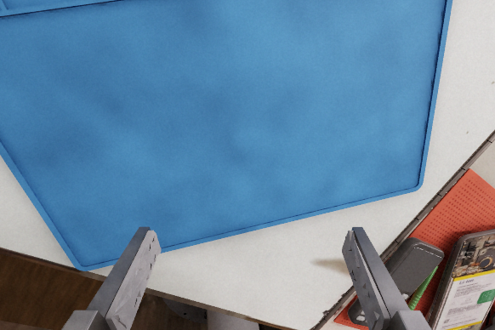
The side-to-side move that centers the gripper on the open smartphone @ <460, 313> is 23.0 cm right.
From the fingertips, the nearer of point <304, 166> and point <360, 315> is point <304, 166>.
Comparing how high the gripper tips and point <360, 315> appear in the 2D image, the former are higher.
